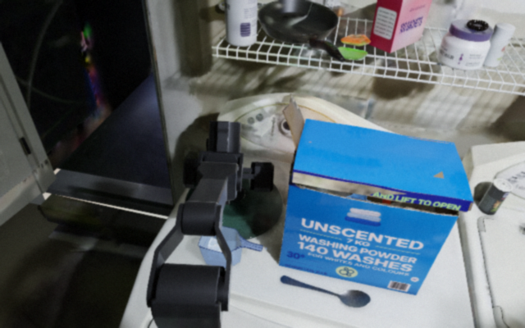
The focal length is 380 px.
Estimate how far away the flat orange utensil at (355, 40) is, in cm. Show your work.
Physical size ≈ 7.3 cm
Edges: (340, 40), (369, 40)
Size in pixels = 369 - 340 = 29 px
Distance = focal length * physical size / size in pixels = 380 * 7.3 / 29 = 95.7 cm
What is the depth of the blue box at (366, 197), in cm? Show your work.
Physical size ≈ 28.3 cm
Edges: (288, 180), (457, 218)
Size in pixels = sqrt((457 - 288)^2 + (218 - 180)^2) = 173 px
Distance = focal length * physical size / size in pixels = 380 * 28.3 / 173 = 62.2 cm
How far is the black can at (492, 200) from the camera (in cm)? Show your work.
Physical size ≈ 9.6 cm
Edges: (484, 213), (505, 180)
Size in pixels = sqrt((505 - 484)^2 + (213 - 180)^2) = 39 px
Distance = focal length * physical size / size in pixels = 380 * 9.6 / 39 = 93.5 cm
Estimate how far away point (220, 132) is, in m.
0.661
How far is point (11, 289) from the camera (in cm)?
172.6
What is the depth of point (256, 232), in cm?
88.4
